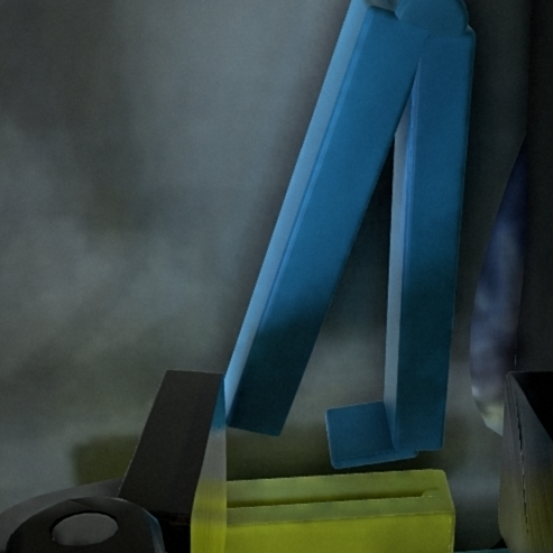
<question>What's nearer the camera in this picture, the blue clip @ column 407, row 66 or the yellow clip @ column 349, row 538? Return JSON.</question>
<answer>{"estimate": "blue clip"}</answer>
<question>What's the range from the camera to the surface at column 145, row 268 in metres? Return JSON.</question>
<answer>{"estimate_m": 0.134}</answer>
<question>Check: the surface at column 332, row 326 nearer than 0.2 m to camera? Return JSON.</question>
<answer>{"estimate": true}</answer>
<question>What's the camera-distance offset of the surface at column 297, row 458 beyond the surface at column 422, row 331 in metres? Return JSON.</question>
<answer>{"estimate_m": 0.031}</answer>
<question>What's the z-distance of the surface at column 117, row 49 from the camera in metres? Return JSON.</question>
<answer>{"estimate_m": 0.120}</answer>
